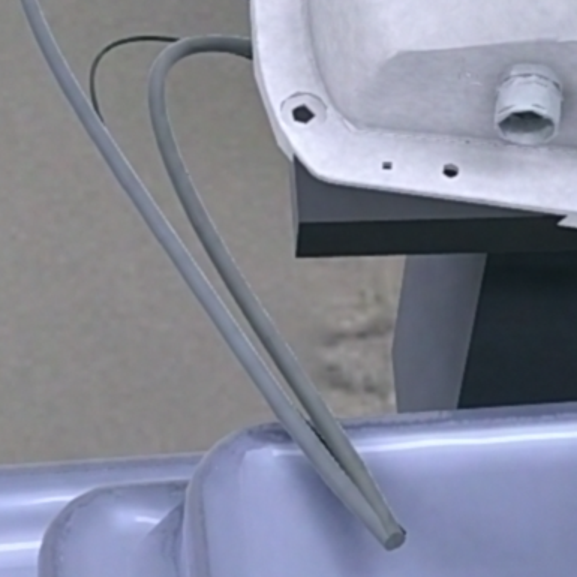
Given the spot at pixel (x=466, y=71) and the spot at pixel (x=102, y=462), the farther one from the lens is the spot at pixel (x=102, y=462).
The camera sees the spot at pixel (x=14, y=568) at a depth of 1344 millimetres.
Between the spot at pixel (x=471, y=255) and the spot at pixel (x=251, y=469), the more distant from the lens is the spot at pixel (x=471, y=255).
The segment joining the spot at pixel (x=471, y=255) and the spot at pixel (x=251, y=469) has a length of 191 millimetres.
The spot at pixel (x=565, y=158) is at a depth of 1033 millimetres.
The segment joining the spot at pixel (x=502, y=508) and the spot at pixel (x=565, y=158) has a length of 144 millimetres.
